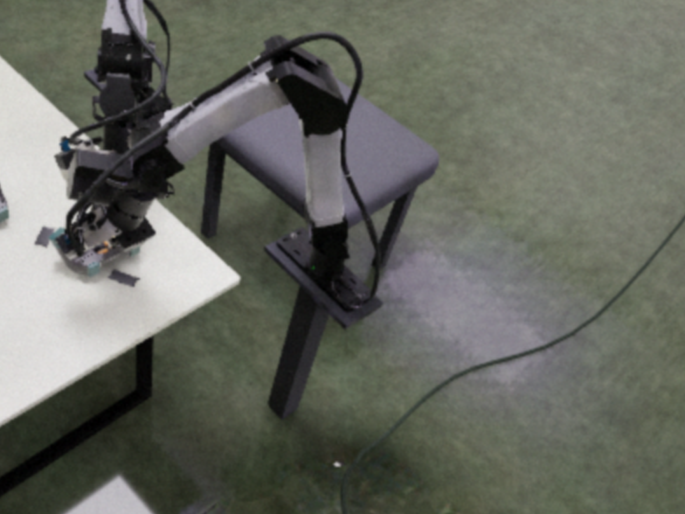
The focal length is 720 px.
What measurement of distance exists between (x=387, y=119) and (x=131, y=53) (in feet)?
2.438

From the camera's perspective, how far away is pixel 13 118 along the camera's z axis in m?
1.440

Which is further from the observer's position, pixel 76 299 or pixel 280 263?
pixel 280 263

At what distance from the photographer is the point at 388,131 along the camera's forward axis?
1.753 meters

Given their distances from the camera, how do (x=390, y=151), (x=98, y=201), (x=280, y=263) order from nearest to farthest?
(x=98, y=201) → (x=280, y=263) → (x=390, y=151)

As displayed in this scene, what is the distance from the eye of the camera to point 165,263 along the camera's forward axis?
49.86 inches

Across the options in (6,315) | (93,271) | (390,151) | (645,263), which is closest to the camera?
(6,315)

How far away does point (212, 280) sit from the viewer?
4.144ft

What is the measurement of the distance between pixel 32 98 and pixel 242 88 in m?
0.738

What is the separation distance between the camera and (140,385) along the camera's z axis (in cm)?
153.3

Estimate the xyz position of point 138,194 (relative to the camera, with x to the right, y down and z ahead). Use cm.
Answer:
(-29.9, -9.1, 104.4)

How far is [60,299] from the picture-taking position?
116.1 cm

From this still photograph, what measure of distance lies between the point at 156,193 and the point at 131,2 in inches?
14.69

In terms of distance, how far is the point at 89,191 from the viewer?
944 millimetres

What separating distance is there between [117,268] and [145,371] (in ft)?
1.134

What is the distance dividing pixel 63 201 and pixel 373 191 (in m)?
0.654

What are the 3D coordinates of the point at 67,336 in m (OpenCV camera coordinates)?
(-0.441, 0.126, 1.115)

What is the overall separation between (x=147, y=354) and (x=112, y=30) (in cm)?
62.9

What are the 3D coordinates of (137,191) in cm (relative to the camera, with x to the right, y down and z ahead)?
(-30.0, -9.6, 104.1)

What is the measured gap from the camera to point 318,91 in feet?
3.198

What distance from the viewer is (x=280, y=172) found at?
5.221 ft

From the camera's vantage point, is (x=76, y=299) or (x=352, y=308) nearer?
(x=76, y=299)

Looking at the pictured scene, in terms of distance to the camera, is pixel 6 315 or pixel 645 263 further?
pixel 645 263
